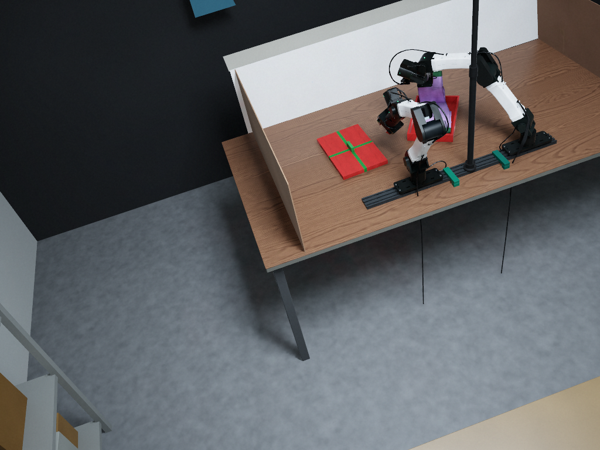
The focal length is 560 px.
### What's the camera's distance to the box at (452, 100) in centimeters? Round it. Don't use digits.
two hundred seventy-one centimetres

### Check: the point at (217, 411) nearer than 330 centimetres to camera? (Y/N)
Y

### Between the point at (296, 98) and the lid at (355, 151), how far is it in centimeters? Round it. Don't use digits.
forty-seven centimetres

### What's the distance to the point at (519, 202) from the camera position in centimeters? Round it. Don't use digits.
three hundred nineteen centimetres

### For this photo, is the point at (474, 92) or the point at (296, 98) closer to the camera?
the point at (474, 92)

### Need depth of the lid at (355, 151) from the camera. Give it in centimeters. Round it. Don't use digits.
two hundred fifty-six centimetres

